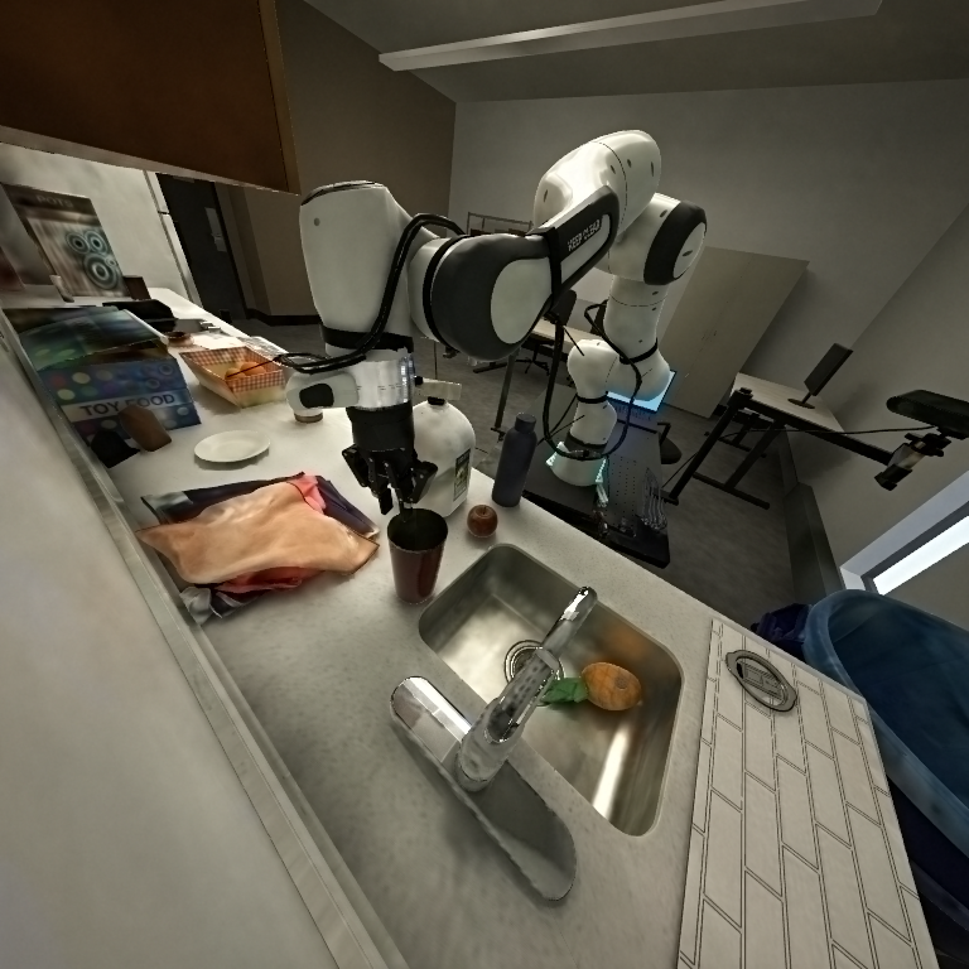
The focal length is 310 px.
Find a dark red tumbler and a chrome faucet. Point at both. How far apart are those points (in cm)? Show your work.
Dark red tumbler: at (425, 548), depth: about 52.9 cm
Chrome faucet: at (483, 761), depth: about 29.8 cm
Difference across the image: about 18.6 cm
Depth difference = 52.9 - 29.8 = 23.1 cm
Distance = sqrt(difference across the image^2 + depth difference^2) = sqrt(18.6^2 + 23.1^2) = 29.7 cm
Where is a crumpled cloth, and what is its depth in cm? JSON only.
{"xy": [235, 524], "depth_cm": 47.7}
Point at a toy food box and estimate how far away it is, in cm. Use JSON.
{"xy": [80, 364], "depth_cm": 62.6}
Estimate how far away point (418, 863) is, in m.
0.301
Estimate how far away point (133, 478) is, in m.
0.627
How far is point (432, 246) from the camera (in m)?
0.288
